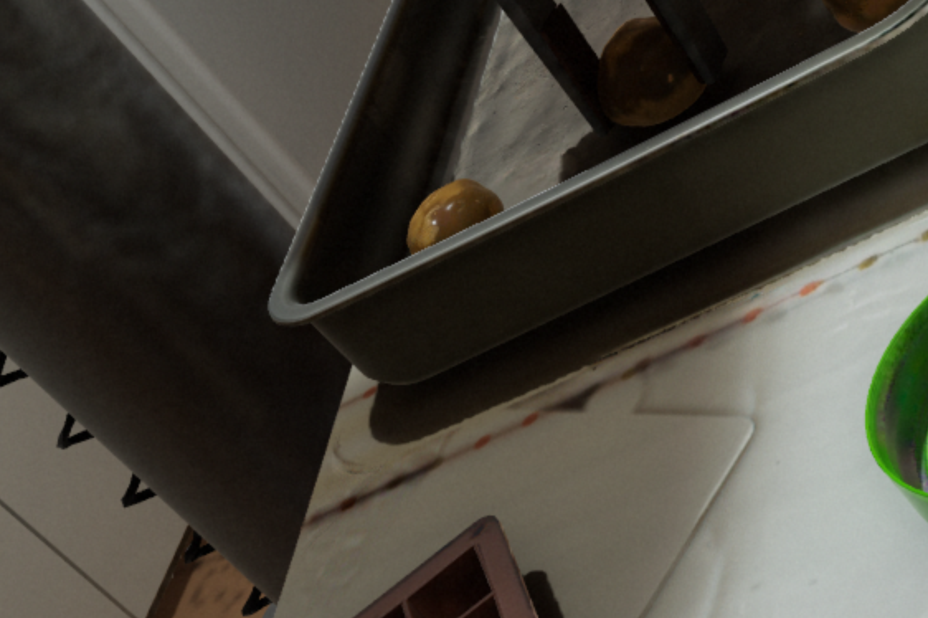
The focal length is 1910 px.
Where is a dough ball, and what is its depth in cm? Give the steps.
Pixel: (644, 71)
Opposite edges: (609, 38), (669, 118)
Size in pixels = √((669 - 609)² + (118 - 38)²) = 100 px
Physical size ≈ 3.8 cm
Distance = focal length · physical size / size in pixels = 1910 · 3.8 / 100 = 72.6 cm
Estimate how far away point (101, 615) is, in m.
2.27
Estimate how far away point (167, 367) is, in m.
0.97
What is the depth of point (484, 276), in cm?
66.4
